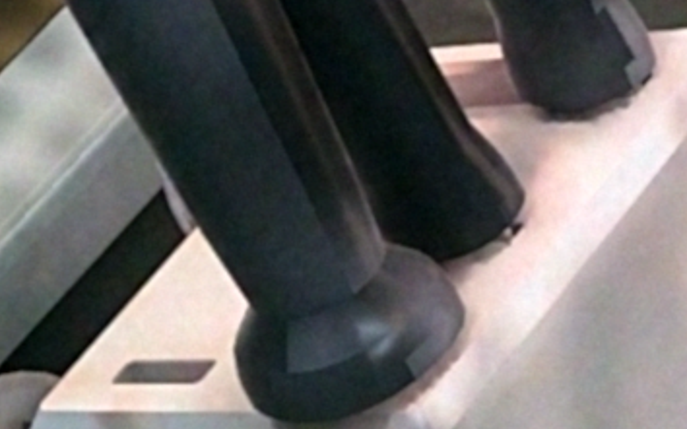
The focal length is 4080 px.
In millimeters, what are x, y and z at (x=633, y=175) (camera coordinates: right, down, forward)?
(31, -4, 436)

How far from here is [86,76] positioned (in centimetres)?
58.6

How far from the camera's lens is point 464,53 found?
1.565 feet

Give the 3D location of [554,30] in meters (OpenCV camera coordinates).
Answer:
(0.023, -0.020, 0.442)

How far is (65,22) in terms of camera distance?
0.59 m

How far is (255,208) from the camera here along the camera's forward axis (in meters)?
0.41

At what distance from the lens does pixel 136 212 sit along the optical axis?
61.0 centimetres

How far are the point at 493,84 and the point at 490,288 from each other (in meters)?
0.04

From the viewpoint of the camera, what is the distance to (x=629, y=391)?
17.11 inches

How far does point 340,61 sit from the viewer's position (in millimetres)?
420

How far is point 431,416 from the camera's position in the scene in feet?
1.36

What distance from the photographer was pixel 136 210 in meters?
0.61

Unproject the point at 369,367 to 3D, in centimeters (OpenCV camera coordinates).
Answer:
(0.3, 1.6, 41.3)
